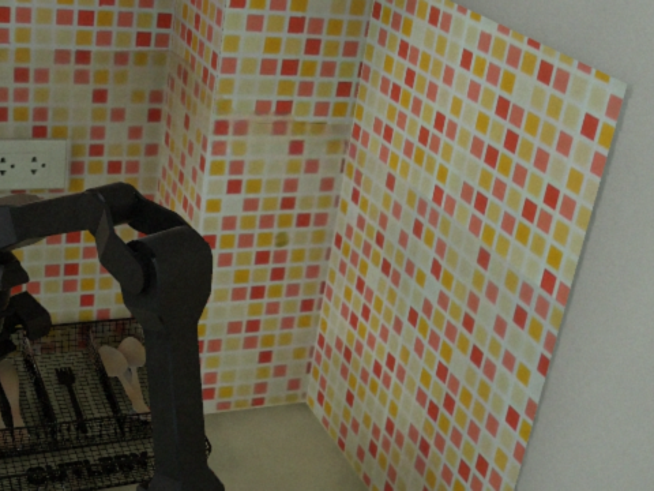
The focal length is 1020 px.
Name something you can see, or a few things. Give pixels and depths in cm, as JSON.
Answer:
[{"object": "silver knife", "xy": [3, 377], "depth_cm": 135.7}]

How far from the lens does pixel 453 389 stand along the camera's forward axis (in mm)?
1090

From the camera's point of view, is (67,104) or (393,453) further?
(67,104)

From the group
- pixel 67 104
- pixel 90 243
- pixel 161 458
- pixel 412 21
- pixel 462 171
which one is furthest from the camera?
pixel 90 243

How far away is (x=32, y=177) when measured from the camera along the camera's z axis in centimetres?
130.9

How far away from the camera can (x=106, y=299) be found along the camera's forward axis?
1.444 m

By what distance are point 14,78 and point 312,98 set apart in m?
0.370

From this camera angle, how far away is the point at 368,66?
1219mm

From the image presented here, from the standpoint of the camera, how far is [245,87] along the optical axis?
118.1cm

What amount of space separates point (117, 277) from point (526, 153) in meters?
0.392

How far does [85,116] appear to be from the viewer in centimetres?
131.1

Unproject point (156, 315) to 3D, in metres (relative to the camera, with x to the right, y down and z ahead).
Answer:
(-0.150, 0.062, 0.896)

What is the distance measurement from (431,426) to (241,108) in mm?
423

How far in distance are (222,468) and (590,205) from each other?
612 millimetres

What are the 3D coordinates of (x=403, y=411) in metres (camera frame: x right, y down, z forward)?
(0.089, 0.192, 1.186)

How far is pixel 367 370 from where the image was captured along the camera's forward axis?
4.143ft

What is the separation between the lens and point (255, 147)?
4.007ft

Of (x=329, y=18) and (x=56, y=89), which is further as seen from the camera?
(x=56, y=89)
